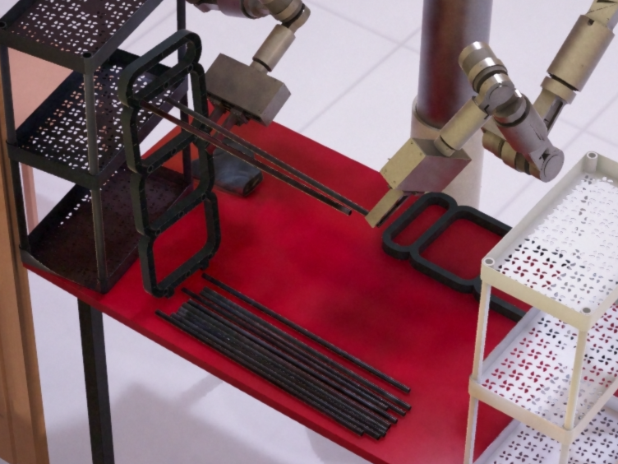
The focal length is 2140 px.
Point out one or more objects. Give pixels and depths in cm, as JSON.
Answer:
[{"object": "white tray shelf", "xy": [582, 324], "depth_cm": 338.3}, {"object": "black bar", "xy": [177, 105], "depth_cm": 390.2}]

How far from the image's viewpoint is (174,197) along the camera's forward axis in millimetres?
4425

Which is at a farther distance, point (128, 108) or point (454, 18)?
point (454, 18)

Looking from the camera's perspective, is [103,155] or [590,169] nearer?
[590,169]

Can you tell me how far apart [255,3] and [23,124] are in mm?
519

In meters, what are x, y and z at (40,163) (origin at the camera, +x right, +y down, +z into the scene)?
(-0.508, -0.130, 4.056)

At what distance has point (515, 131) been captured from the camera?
12.030 feet

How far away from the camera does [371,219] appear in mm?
3673

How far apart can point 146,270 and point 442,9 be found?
2.529 feet

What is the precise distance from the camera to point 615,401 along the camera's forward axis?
3993 mm

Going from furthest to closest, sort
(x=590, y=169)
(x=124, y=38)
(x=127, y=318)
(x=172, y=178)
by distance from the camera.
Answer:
(x=172, y=178)
(x=127, y=318)
(x=124, y=38)
(x=590, y=169)

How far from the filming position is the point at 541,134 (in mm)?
3708

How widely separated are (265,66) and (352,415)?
0.704m

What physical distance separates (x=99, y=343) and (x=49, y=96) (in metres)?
0.586

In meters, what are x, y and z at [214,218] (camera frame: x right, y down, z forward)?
(-0.186, -0.027, 4.234)

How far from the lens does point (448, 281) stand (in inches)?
166.82

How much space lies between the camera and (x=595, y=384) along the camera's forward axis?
3683mm

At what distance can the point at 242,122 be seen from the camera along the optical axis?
4127mm
